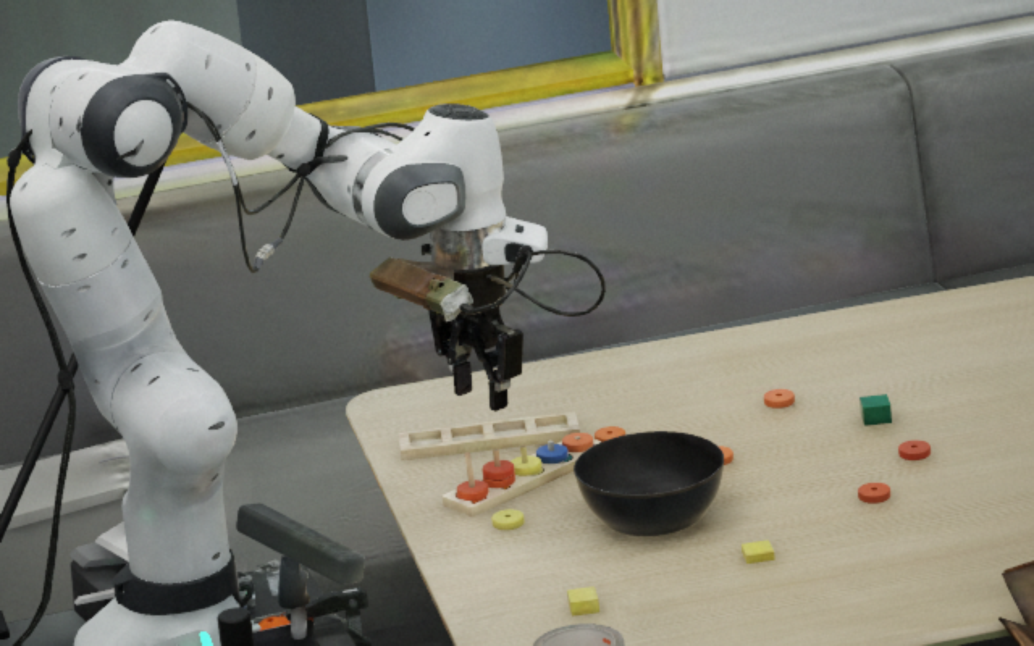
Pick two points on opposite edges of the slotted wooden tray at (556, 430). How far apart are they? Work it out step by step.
True size ~ 21.3 cm
Edges: (400, 446), (578, 425)
Size in the image = sqrt((578 - 400)**2 + (446 - 425)**2) = 179 px
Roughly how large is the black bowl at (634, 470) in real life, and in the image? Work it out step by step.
True size ~ 16.0 cm
Edges: (577, 483), (720, 483)
Size in the image = 720 - 577 = 143 px
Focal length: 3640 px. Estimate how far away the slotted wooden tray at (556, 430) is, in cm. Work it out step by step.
Depth = focal length * true size / size in the image = 3640 * 21.3 / 179 = 433.1 cm
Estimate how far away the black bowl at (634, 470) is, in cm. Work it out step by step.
Depth = focal length * true size / size in the image = 3640 * 16.0 / 143 = 407.3 cm
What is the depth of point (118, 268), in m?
3.78
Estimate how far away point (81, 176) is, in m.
3.76
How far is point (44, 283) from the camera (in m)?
3.79
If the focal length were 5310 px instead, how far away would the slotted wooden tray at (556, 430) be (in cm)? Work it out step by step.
Depth = focal length * true size / size in the image = 5310 * 21.3 / 179 = 631.9 cm
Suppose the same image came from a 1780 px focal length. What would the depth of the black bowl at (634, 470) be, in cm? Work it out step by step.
Depth = focal length * true size / size in the image = 1780 * 16.0 / 143 = 199.2 cm
